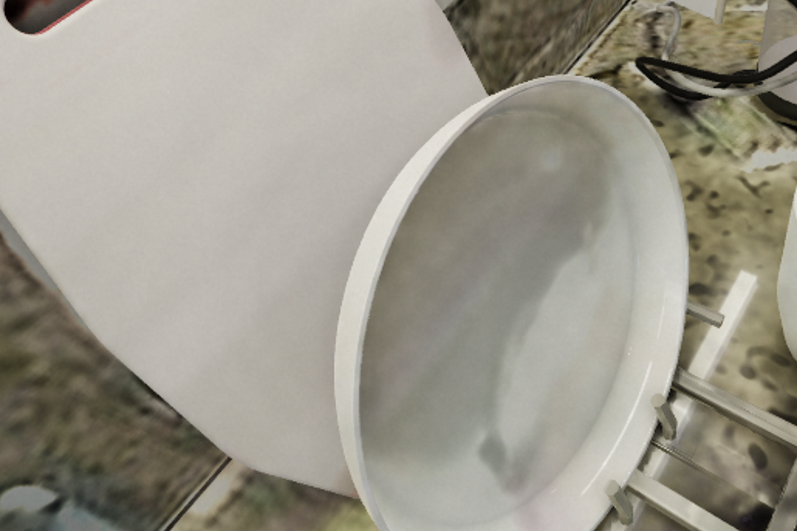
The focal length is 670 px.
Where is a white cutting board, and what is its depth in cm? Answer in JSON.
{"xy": [178, 171], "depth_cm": 25.9}
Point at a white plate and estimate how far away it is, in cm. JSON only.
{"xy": [444, 361], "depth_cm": 27.4}
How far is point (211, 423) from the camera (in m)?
0.284
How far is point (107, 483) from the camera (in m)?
0.332
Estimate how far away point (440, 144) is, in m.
0.232
